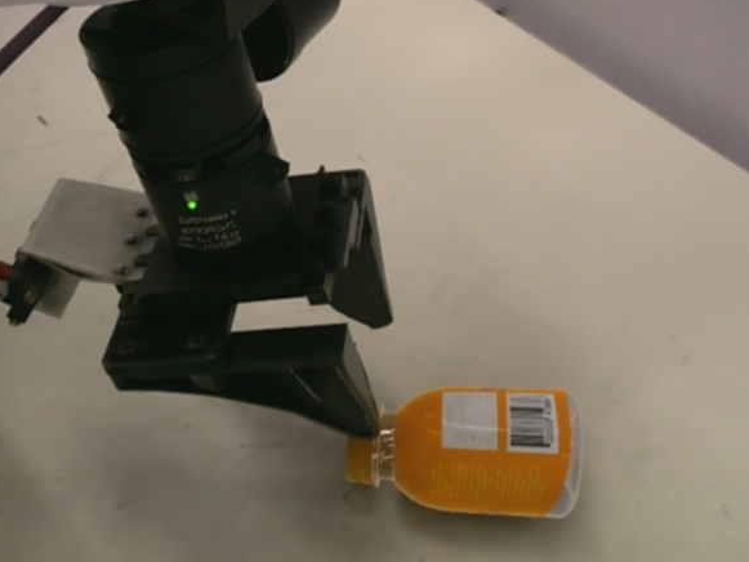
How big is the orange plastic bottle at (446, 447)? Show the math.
True span ≈ 10.9 cm
Opposite edges: (363, 443), (581, 454)
Apparent span = √((581 − 363)² + (454 − 443)²) = 218 px
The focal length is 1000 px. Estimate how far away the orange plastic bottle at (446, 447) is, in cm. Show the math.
Distance = focal length × true span / apparent span = 1000 × 10.9 / 218 = 50.0 cm
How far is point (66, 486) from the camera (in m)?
0.530
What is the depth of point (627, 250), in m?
0.679
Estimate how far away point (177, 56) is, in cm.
35.7
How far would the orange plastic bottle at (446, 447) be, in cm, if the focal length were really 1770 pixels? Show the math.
Distance = focal length × true span / apparent span = 1770 × 10.9 / 218 = 88.5 cm
